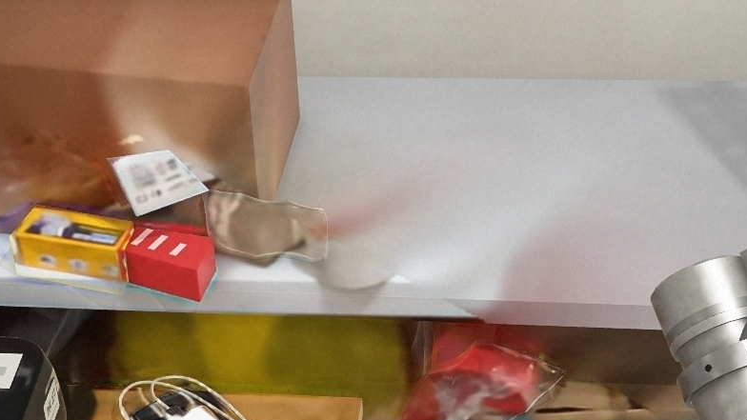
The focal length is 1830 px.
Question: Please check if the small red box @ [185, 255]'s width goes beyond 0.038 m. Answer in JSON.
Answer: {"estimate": true}

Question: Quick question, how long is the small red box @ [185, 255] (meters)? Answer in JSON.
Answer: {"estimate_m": 0.08}

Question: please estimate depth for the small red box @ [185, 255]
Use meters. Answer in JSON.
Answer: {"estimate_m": 1.62}

